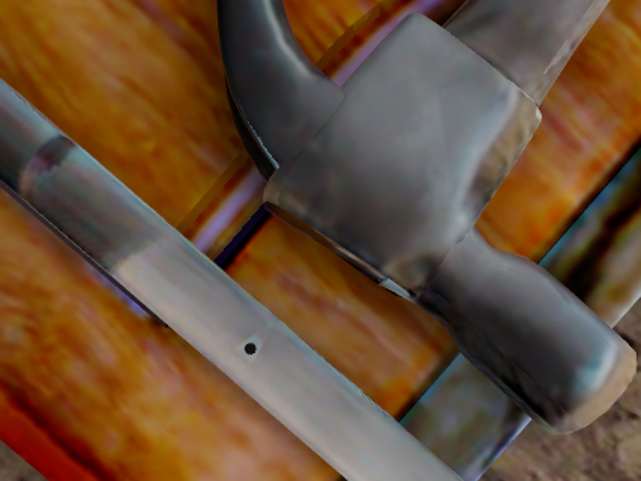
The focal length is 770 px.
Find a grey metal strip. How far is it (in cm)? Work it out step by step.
Pixel: (356, 426)
Edge pixels: (99, 264), (149, 206)
Size in pixels = √((149 - 99)² + (264 - 206)²) = 77 px
Physical size ≈ 1.8 cm
Depth = focal length · physical size / size in pixels = 770 · 1.8 / 77 = 18.0 cm
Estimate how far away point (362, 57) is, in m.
0.188
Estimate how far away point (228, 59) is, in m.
0.160
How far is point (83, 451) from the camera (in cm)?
18.9
